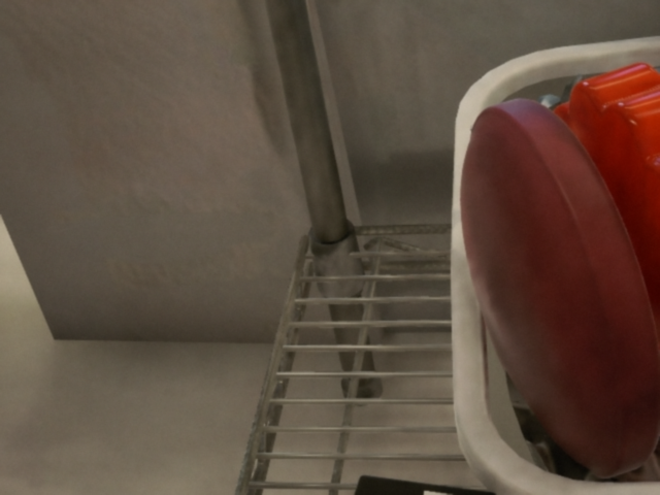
How far back from the lens is the spot at pixel (119, 204)? [mm]

896 millimetres

What's the z-distance of the spot at pixel (394, 41) from the camera? [mm]

788 millimetres

Compute the norm of the vector from the spot at pixel (330, 332) to the spot at pixel (193, 483). [mm]

150 millimetres

Calculate the distance from the spot at pixel (394, 41) to the spot at pixel (514, 453). [mm]

354 millimetres

Does the gap between the lens and the spot at pixel (514, 453) exceed 1000 millimetres?

nope

The spot at pixel (169, 48) vs the spot at pixel (330, 332): is the first one farther from the camera?

nope

Determine the distance from the spot at pixel (169, 48) to the spot at pixel (340, 394). [mm]

271 millimetres

